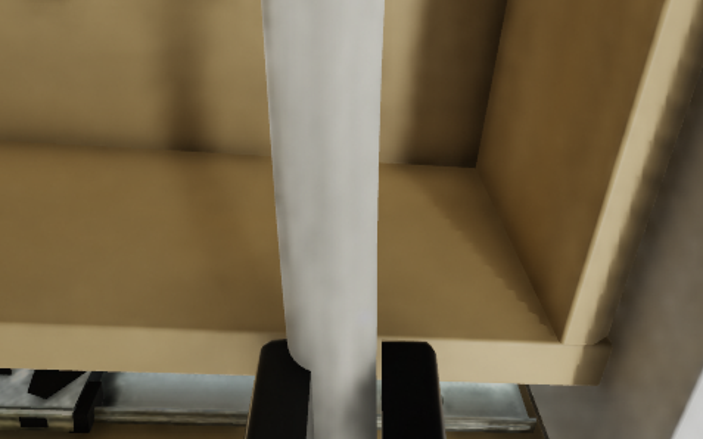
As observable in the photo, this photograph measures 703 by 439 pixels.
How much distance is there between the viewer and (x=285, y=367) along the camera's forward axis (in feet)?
0.242

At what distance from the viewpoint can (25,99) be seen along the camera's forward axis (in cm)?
18.1

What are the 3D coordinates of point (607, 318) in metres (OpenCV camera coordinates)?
(0.054, 0.021, 0.124)

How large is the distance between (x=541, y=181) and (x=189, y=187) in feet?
0.318

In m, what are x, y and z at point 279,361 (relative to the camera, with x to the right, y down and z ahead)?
(-0.009, 0.017, 0.075)

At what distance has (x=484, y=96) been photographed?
0.604 feet

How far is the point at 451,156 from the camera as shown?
0.639ft

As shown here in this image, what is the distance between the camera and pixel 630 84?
0.325ft

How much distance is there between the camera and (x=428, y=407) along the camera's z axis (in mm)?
68

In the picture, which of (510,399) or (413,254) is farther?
(510,399)

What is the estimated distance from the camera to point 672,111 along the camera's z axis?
9.9cm

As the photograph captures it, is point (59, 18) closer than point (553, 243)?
No

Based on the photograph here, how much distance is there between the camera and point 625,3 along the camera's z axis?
10.1 centimetres

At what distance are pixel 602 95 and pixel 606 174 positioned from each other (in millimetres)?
15

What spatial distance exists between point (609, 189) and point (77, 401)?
0.555ft

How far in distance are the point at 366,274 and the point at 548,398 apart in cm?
11.4

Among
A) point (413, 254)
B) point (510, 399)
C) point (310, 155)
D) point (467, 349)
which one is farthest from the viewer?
point (510, 399)

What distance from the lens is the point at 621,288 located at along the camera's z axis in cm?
12.1

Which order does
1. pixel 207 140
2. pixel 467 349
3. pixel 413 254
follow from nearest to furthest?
1. pixel 467 349
2. pixel 413 254
3. pixel 207 140

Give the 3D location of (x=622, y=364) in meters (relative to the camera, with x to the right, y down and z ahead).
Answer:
(0.056, 0.030, 0.123)

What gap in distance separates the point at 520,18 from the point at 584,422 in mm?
103

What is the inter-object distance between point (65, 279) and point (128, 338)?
0.077 feet

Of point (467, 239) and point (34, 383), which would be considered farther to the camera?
point (34, 383)
